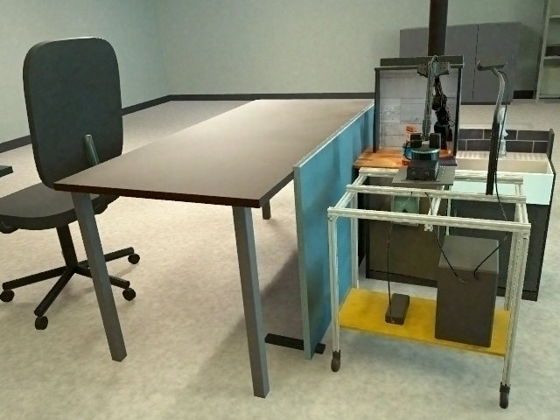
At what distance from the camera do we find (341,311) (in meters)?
1.658

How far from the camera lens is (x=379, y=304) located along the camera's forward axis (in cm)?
168.1

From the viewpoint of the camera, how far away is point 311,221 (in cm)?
156.7

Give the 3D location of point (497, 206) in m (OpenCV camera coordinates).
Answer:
(0.836, -0.015, 1.841)

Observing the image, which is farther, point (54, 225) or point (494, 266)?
point (54, 225)

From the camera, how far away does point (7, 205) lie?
6.627 ft

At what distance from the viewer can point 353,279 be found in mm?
1791

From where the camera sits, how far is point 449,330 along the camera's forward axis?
1.452 metres

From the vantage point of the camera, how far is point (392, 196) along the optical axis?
6.470ft

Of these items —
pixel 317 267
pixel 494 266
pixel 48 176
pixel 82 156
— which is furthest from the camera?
pixel 82 156

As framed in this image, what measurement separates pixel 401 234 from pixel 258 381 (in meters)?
0.892

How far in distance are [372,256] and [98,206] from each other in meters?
1.199

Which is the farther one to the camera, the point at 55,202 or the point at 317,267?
the point at 55,202

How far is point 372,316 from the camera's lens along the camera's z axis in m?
1.621

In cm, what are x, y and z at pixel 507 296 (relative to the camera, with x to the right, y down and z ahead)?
(75.0, 28.5, 158.2)

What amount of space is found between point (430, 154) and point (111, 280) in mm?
1454

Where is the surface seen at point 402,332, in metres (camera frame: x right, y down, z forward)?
(0.389, 0.392, 1.527)

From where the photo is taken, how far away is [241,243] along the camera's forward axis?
1.339 metres

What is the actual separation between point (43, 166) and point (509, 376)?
1.702m

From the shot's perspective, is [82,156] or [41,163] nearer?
[41,163]

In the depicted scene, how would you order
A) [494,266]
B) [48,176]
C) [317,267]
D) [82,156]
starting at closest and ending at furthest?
[494,266] < [317,267] < [48,176] < [82,156]

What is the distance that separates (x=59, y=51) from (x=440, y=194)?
1.400m

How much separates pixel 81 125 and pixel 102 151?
17.1cm
